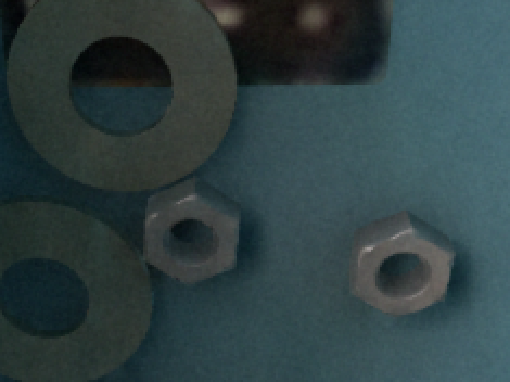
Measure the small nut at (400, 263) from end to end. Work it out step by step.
True size: about 1.1 cm
Endpoints: (349, 284), (451, 244)
Apparent size = sqrt((451 - 349)^2 + (284 - 244)^2) = 110 px
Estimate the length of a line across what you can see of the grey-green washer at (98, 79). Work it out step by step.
True size: about 2.3 cm
Endpoints: (7, 79), (236, 79)
Apparent size = 236 - 7 = 229 px
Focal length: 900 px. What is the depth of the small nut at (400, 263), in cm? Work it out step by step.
Depth = focal length * true size / apparent size = 900 * 1.1 / 110 = 9.0 cm
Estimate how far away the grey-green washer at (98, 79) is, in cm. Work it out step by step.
Depth = focal length * true size / apparent size = 900 * 2.3 / 229 = 9.0 cm
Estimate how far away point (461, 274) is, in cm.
10.1
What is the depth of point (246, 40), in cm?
9.0
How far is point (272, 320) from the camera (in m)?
0.106
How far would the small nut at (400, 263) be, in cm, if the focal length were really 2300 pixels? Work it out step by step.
Depth = focal length * true size / apparent size = 2300 * 1.1 / 110 = 23.0 cm
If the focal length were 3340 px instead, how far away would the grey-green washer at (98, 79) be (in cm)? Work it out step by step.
Depth = focal length * true size / apparent size = 3340 * 2.3 / 229 = 33.5 cm
